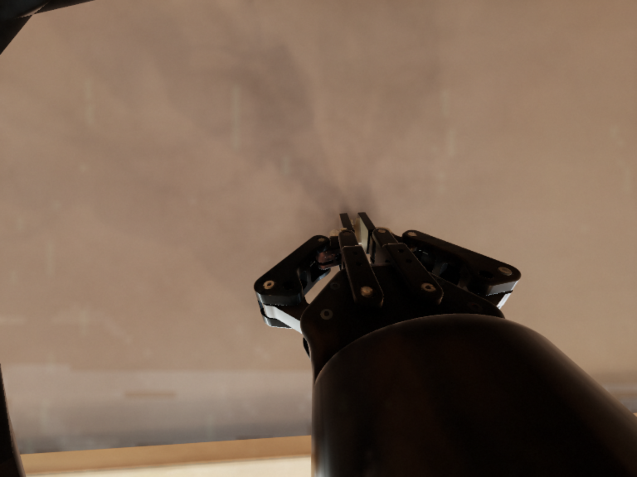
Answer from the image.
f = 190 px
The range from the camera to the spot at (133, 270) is 18 cm.
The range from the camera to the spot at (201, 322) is 18 cm.
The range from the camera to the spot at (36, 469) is 15 cm.
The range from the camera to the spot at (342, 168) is 19 cm.
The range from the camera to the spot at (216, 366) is 18 cm.
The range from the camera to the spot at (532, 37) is 21 cm.
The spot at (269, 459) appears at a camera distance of 15 cm.
